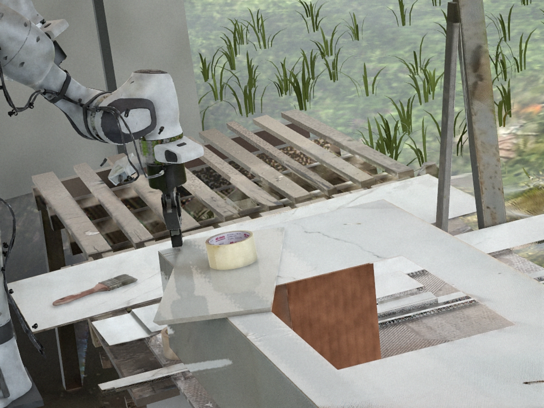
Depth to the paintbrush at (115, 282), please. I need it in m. 3.91 meters
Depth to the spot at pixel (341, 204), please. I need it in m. 4.27 meters
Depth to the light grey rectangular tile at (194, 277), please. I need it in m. 2.83 meters
